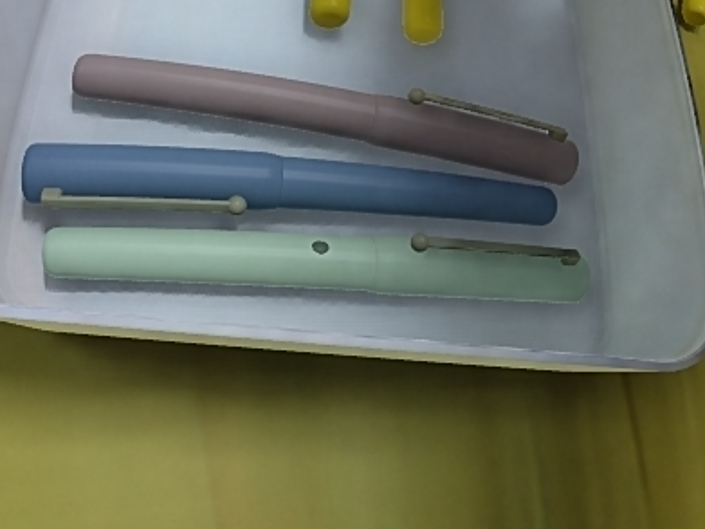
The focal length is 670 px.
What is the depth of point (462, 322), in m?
0.178
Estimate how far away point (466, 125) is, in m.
0.173
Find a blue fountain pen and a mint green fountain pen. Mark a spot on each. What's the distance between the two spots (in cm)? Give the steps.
Blue fountain pen: pixel (311, 176), depth ~ 15.5 cm
Mint green fountain pen: pixel (298, 266), depth ~ 15.2 cm
Offset in the image plane ~ 2.2 cm
Depth offset = 15.5 - 15.2 = 0.3 cm
Distance = sqrt(offset in the image plane**2 + depth offset**2) = sqrt(2.2**2 + 0.3**2) = 2.2 cm
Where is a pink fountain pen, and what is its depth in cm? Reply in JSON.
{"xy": [307, 103], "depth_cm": 15.9}
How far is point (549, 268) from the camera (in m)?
0.174
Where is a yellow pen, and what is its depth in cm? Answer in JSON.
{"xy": [695, 15], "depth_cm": 23.5}
